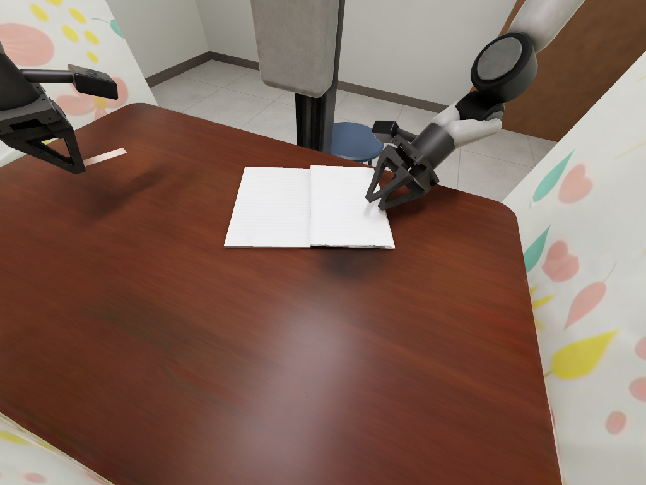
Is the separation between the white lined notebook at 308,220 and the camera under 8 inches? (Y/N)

N

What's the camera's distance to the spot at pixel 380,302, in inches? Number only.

13.5

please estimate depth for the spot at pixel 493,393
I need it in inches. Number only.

11.2

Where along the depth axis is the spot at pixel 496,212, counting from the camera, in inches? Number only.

18.5

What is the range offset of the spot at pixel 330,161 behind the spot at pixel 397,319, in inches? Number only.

8.2

